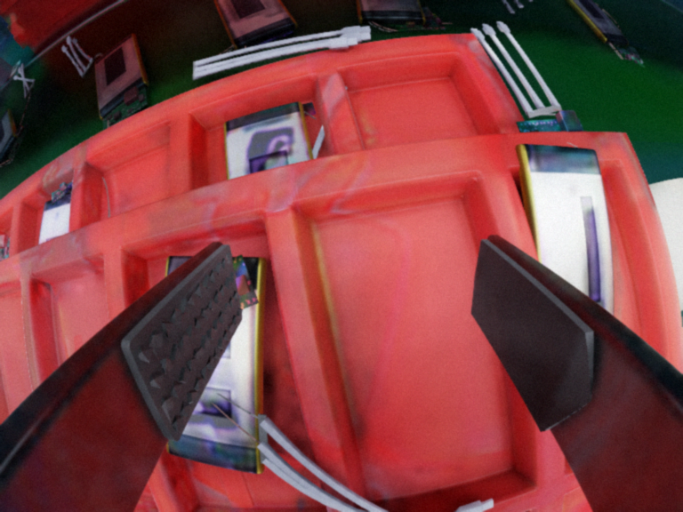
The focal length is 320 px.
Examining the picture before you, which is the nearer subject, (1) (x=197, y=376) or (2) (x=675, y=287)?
(1) (x=197, y=376)

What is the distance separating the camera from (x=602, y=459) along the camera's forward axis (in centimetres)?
3.0

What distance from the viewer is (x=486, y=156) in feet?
0.459

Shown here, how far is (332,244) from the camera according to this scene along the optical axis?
0.160 metres

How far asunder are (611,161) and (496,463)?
18.8 centimetres

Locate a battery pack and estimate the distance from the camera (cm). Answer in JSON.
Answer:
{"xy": [115, 96], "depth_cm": 21.4}

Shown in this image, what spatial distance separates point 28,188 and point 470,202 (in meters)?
0.366

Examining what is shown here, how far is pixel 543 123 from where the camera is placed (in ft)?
0.480

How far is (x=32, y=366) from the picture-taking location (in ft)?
0.449

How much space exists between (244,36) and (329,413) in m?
0.281

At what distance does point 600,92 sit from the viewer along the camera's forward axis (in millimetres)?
201

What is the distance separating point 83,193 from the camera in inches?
7.21

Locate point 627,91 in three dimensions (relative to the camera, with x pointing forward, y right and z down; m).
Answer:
(0.201, 0.300, -0.173)

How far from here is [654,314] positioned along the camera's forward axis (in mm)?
123

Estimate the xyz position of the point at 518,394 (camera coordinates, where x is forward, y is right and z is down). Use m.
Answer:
(0.129, 0.087, 0.068)

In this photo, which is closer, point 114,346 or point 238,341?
point 114,346

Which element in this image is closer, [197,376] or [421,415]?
[197,376]

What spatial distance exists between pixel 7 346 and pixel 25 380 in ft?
0.135
